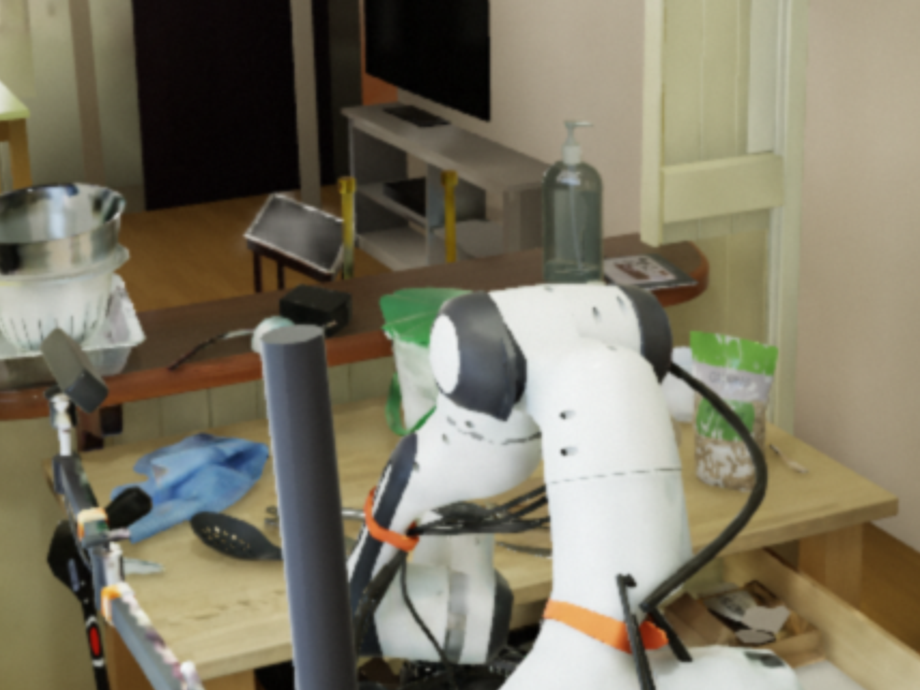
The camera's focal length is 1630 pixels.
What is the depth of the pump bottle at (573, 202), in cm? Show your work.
Actual size ≈ 9.6 cm
Opposite edges: (541, 202), (601, 202)
Apparent size = 601 - 541 = 60 px
Distance from the camera = focal length · actual size / apparent size = 1630 · 9.6 / 60 = 260.8 cm
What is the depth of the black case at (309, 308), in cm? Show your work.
Actual size ≈ 11.4 cm
Opposite edges: (279, 303), (352, 317)
Apparent size = √((352 - 279)² + (317 - 303)²) = 74 px
Distance from the camera = focal length · actual size / apparent size = 1630 · 11.4 / 74 = 251.1 cm
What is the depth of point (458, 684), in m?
1.743
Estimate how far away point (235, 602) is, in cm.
203.1
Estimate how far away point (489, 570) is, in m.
1.681
